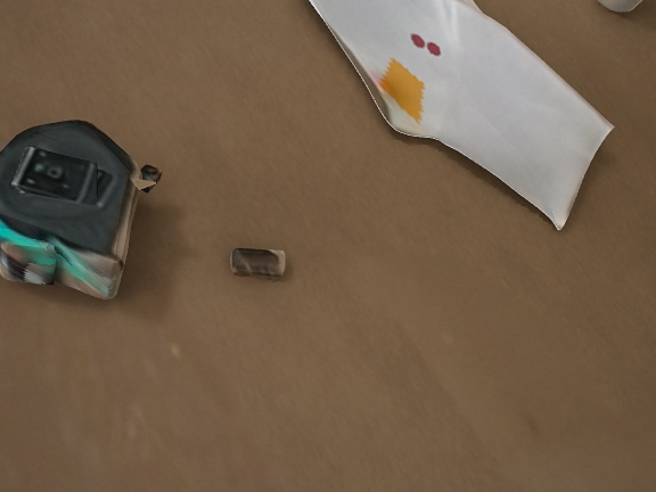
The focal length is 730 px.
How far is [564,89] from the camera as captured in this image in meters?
0.50

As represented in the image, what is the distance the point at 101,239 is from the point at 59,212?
2.0 centimetres

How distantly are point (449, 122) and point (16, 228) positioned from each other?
276 mm

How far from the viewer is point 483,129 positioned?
476 mm

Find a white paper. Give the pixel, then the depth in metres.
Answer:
[494,115], 0.484 metres

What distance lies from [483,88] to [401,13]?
0.08 metres

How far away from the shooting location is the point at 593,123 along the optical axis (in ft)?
1.62

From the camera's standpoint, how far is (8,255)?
1.025ft

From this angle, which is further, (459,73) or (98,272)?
(459,73)

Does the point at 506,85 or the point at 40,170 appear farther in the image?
the point at 506,85

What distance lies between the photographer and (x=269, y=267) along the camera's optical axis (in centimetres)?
37.4

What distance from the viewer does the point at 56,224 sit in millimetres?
307

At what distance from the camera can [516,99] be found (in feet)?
1.61

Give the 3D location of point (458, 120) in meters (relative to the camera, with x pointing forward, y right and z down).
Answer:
(0.475, 0.085, -0.082)

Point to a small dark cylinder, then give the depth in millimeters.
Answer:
(268, 259), 373 millimeters

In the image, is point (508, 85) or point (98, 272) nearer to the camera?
point (98, 272)

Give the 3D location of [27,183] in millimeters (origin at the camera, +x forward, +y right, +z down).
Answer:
(310, -127, -26)

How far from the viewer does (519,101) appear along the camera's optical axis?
0.49 m

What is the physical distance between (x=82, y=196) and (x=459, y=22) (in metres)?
0.31
